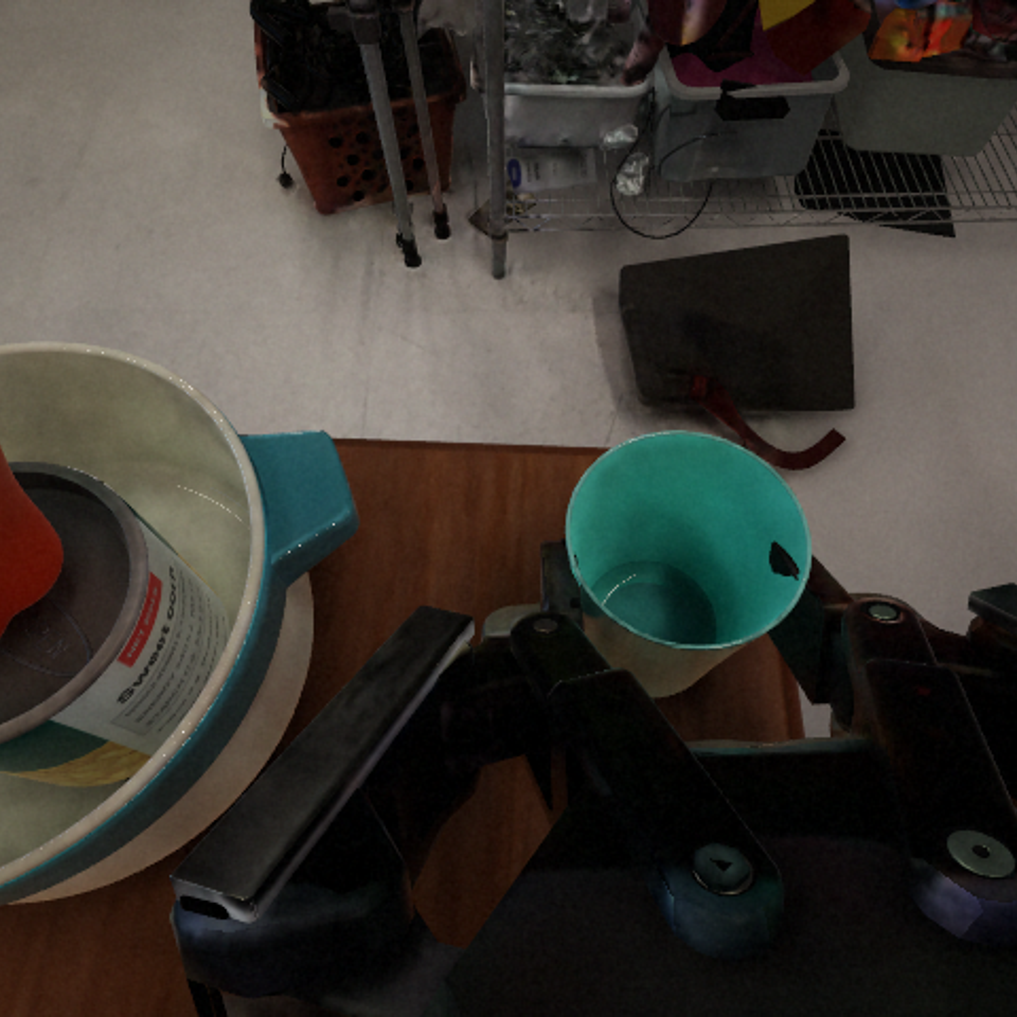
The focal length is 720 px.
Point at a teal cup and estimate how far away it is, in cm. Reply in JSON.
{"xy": [687, 520], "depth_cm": 18.3}
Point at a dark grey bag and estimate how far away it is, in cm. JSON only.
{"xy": [719, 350], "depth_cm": 100.8}
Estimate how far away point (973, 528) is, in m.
1.06
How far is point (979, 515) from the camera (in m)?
1.07
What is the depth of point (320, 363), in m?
1.20
